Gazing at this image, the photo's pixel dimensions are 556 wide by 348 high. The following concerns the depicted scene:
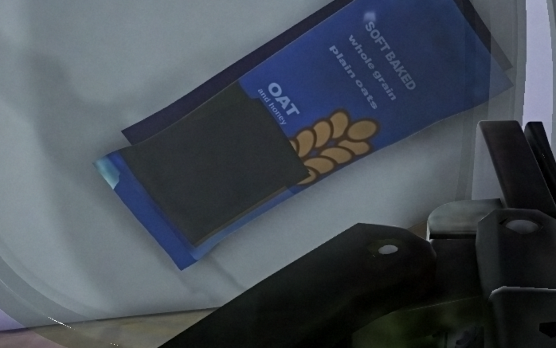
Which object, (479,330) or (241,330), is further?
(479,330)

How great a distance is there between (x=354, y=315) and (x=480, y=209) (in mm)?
37

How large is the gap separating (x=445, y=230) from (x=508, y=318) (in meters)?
0.038

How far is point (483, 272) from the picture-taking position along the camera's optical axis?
0.114 metres

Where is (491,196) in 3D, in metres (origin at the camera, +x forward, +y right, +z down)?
(0.150, 0.034, 0.004)

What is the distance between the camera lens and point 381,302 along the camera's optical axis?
11.4cm

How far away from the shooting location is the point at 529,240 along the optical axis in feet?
0.393

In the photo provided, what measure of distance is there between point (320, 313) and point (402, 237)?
2.1 centimetres

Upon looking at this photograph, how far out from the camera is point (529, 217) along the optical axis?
126 millimetres

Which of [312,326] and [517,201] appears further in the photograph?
[517,201]

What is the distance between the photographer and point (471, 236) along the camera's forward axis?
0.439 feet

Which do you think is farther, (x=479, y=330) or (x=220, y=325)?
(x=479, y=330)

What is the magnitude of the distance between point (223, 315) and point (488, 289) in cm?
3.1

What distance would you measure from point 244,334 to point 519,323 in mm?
30

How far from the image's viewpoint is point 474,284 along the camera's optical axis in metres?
0.121

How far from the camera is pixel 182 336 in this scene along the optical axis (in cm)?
10.5

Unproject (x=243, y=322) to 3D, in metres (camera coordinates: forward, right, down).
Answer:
(0.107, -0.004, 0.017)

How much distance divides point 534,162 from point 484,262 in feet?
0.124

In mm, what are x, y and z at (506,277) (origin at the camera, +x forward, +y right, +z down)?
(112, 27, 12)

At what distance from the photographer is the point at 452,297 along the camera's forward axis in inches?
4.70

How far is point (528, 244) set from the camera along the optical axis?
0.119 metres
